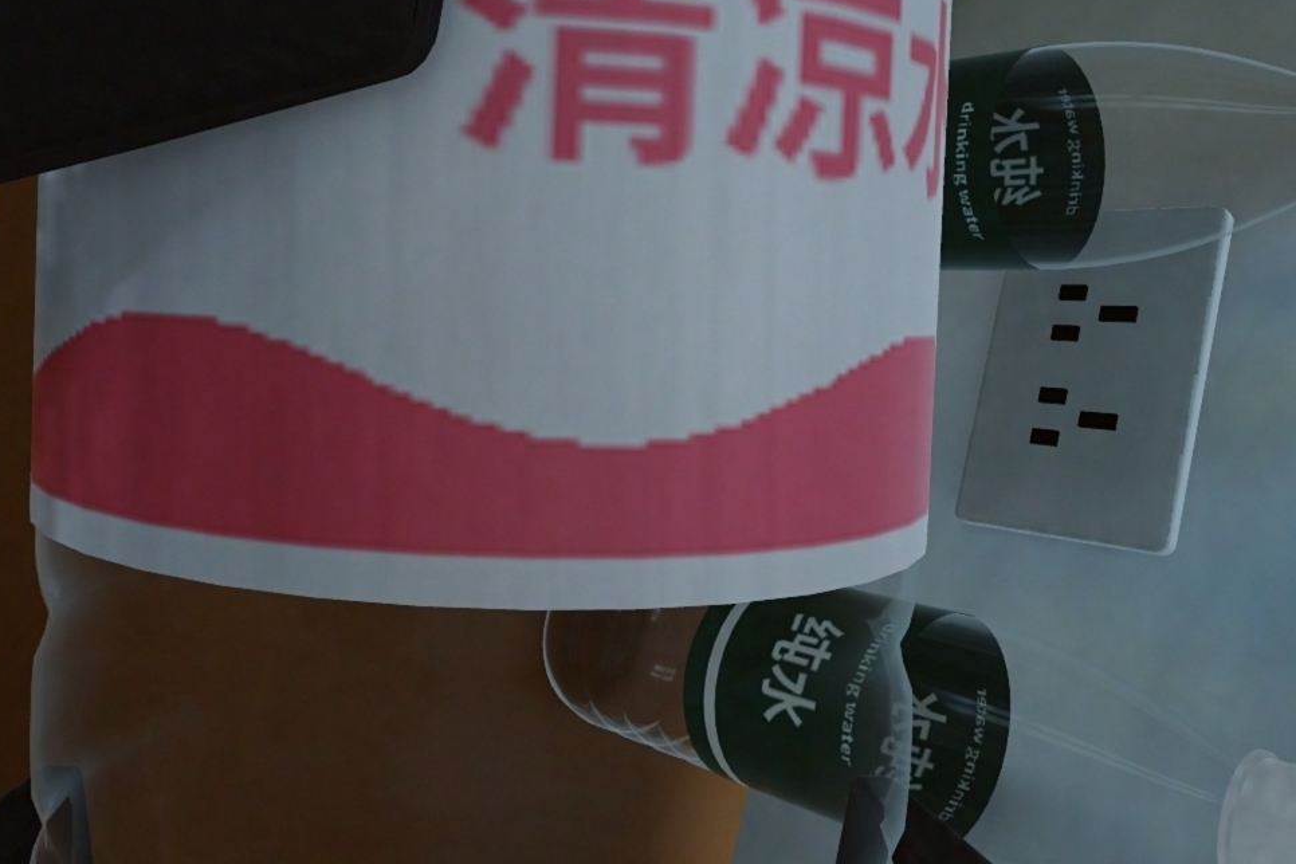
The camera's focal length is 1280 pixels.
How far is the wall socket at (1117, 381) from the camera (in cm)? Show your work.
True size ≈ 7.4 cm
Edge pixels: (986, 358), (1202, 396)
Apparent size = sqrt((1202 - 986)^2 + (396 - 358)^2) = 219 px
Distance = focal length * true size / apparent size = 1280 * 7.4 / 219 = 43.3 cm
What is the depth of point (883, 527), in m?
0.078
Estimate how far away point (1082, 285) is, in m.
0.447
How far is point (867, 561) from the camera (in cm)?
7.7
